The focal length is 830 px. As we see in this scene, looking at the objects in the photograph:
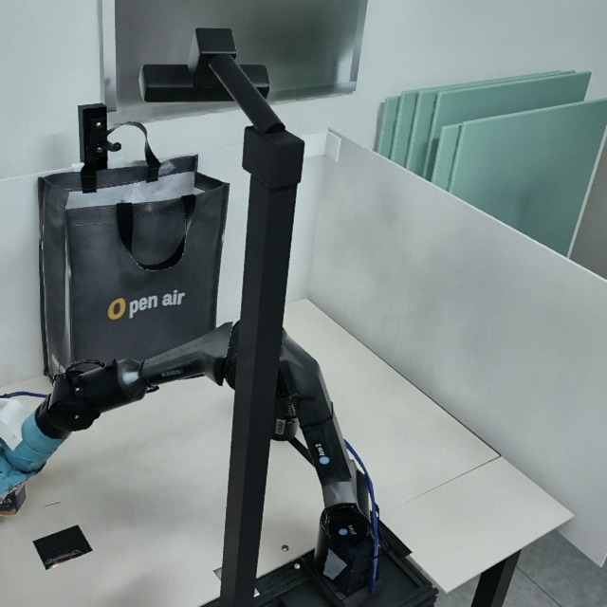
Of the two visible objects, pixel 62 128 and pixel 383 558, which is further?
pixel 62 128

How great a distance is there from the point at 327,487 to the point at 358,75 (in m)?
1.019

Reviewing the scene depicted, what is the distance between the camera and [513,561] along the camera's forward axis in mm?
1518

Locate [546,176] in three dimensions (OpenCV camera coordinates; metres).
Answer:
(0.621, -0.323, 2.129)

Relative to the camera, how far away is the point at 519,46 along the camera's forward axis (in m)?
2.087

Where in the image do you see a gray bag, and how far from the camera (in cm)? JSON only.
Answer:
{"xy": [102, 273], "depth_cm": 135.5}

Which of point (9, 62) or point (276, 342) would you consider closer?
point (276, 342)

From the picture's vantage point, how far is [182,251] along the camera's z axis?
1383mm

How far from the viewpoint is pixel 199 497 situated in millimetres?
1339

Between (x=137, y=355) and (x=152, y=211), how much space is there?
0.989ft

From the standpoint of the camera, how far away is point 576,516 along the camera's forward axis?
139.6cm

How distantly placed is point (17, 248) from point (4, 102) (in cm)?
24.3

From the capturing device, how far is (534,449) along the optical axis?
1.436 meters

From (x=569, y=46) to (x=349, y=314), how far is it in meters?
1.020

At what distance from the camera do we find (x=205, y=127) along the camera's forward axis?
164.8 centimetres

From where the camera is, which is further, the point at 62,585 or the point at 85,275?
the point at 85,275

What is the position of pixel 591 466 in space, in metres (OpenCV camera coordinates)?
(0.464, 0.262, 1.343)

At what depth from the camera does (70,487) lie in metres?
1.330
